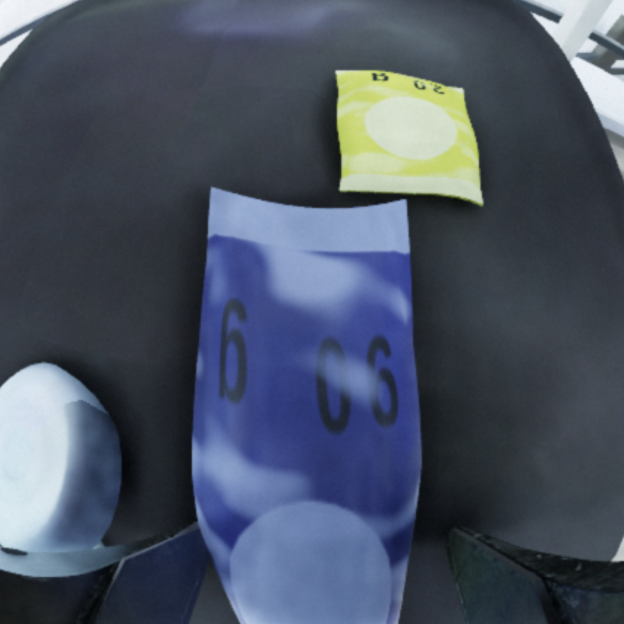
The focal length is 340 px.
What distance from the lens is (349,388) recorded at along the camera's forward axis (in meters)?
0.080

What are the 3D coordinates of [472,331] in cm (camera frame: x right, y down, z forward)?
(5.8, 0.8, 11.4)

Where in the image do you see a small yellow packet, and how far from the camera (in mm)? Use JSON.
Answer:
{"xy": [424, 116], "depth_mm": 118}

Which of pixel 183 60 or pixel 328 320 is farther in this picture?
pixel 183 60

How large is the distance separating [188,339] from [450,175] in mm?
117

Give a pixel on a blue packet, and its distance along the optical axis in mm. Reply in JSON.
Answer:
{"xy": [325, 607], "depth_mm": 73}

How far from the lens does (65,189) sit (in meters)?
0.133

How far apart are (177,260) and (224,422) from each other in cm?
6.9

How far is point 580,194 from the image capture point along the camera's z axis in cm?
13.0

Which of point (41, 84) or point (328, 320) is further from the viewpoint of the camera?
point (41, 84)

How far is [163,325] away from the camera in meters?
0.116

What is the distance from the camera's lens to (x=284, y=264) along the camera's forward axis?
8.7 cm

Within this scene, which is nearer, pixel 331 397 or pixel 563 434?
pixel 331 397

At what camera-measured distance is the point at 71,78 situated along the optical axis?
0.151 meters

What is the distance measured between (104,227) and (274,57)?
0.124 meters

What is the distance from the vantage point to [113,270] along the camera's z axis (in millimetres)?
121

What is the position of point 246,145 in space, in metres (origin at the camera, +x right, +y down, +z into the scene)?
(-0.030, -0.072, 0.134)

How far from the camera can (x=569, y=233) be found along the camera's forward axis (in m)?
0.125
